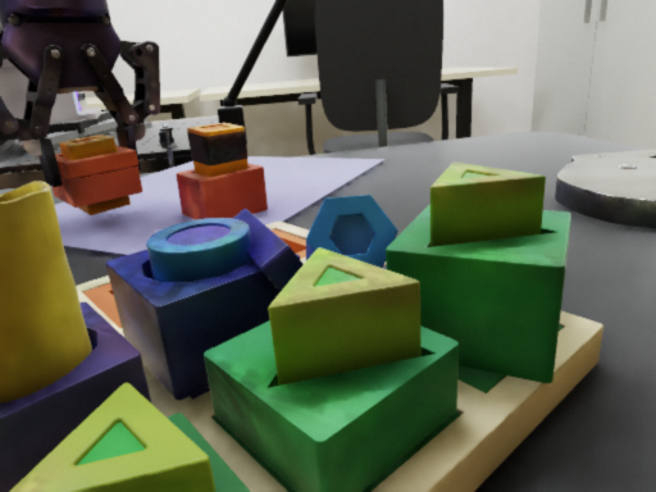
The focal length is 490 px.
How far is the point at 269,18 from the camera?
90.6 cm

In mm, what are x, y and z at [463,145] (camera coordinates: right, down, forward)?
(177, -131, 643)

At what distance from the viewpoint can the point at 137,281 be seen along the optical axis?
0.169m

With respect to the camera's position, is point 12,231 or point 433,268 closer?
point 12,231

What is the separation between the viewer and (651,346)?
0.201m

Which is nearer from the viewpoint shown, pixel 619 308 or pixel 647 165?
pixel 619 308

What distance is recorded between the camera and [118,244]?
0.364 metres

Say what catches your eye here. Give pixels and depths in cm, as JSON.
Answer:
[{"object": "green block", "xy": [361, 426], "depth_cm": 11.7}, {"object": "orange-red block", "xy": [80, 191], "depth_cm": 38.3}, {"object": "yellow-green block", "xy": [306, 317], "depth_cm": 12.6}, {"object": "blue round peg", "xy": [209, 236], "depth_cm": 18.2}, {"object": "yellow-green triangular peg", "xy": [508, 199], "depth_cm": 16.4}, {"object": "red block", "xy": [64, 168], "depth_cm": 37.6}]

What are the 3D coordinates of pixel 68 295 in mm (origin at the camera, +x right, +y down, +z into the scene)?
(-75, 14, 143)

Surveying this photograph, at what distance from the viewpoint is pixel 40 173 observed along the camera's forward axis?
68.2 cm

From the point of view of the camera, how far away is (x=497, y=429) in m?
0.142

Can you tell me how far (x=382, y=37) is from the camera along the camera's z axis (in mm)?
1777

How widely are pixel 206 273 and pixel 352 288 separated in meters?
0.062

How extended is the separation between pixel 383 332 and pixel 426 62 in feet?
6.099

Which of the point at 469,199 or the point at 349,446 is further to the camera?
the point at 469,199

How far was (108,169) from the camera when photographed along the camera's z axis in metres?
0.393

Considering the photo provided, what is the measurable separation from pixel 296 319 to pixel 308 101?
1973mm

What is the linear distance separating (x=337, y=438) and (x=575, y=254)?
23.5cm
